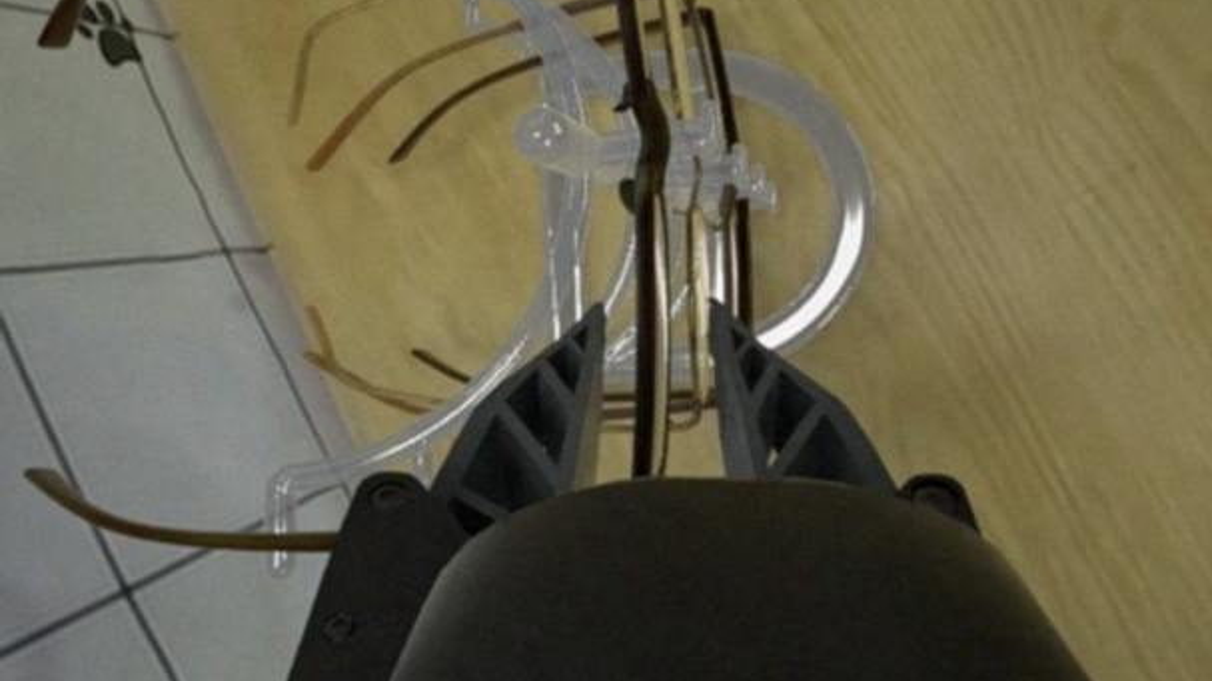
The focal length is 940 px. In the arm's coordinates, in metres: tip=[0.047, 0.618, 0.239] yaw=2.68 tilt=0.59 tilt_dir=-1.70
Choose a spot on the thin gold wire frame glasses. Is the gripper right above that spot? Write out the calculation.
Thin gold wire frame glasses: at (697, 254)
Where the gripper would land: (766, 286)
Offset right in the image ≈ -0.004 m
Offset up in the image ≈ 0.015 m
Image right, in the arm's axes = (cos(yaw), sin(yaw)) = (cos(2.68), sin(2.68)) = (-0.895, 0.445)
Image up, in the arm's axes = (-sin(yaw), cos(yaw)) = (-0.445, -0.895)
Move = offset right × image right + offset up × image up = -0.004 × (-0.895, 0.445) + 0.015 × (-0.445, -0.895) = (-0.003, -0.015) m
New position = tip + move = (0.047, 0.618) + (-0.003, -0.015) = (0.044, 0.603) m
Length of the move = √((-0.003)² + (-0.015)²) = 0.015 m
Lined up (within 0.02 m)? 0.015 < 0.02, so yes
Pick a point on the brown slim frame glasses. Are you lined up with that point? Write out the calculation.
Brown slim frame glasses: at (504, 30)
Where the gripper would land: (766, 286)
Offset right in the image ≈ -0.077 m
Offset up in the image ≈ 0.089 m
Image right, in the arm's axes = (cos(yaw), sin(yaw)) = (cos(2.68), sin(2.68)) = (-0.895, 0.445)
Image up, in the arm's axes = (-sin(yaw), cos(yaw)) = (-0.445, -0.895)
Move = offset right × image right + offset up × image up = -0.077 × (-0.895, 0.445) + 0.089 × (-0.445, -0.895) = (0.029, -0.114) m
New position = tip + move = (0.047, 0.618) + (0.029, -0.114) = (0.076, 0.504) m
Length of the move = √(0.029² + (-0.114)²) = 0.118 m
Lined up (within 0.02 m)? 0.118 ≥ 0.02, so no
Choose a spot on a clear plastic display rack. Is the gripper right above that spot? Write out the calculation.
Clear plastic display rack: at (564, 84)
Where the gripper would land: (766, 286)
Offset right in the image ≈ -0.023 m
Offset up in the image ≈ 0.050 m
Image right, in the arm's axes = (cos(yaw), sin(yaw)) = (cos(2.68), sin(2.68)) = (-0.895, 0.445)
Image up, in the arm's axes = (-sin(yaw), cos(yaw)) = (-0.445, -0.895)
Move = offset right × image right + offset up × image up = -0.023 × (-0.895, 0.445) + 0.050 × (-0.445, -0.895) = (-0.002, -0.055) m
New position = tip + move = (0.047, 0.618) + (-0.002, -0.055) = (0.045, 0.563) m
Length of the move = √((-0.002)² + (-0.055)²) = 0.055 m
Lined up (within 0.02 m)? 0.055 ≥ 0.02, so no
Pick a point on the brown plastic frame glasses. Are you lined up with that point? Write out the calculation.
Brown plastic frame glasses: at (404, 152)
Where the gripper would land: (766, 286)
Offset right in the image ≈ -0.148 m
Offset up in the image ≈ 0.057 m
Image right, in the arm's axes = (cos(yaw), sin(yaw)) = (cos(2.68), sin(2.68)) = (-0.895, 0.445)
Image up, in the arm's axes = (-sin(yaw), cos(yaw)) = (-0.445, -0.895)
Move = offset right × image right + offset up × image up = -0.148 × (-0.895, 0.445) + 0.057 × (-0.445, -0.895) = (0.107, -0.117) m
New position = tip + move = (0.047, 0.618) + (0.107, -0.117) = (0.154, 0.501) m
Length of the move = √(0.107² + (-0.117)²) = 0.159 m
Lined up (within 0.02 m)? 0.159 ≥ 0.02, so no
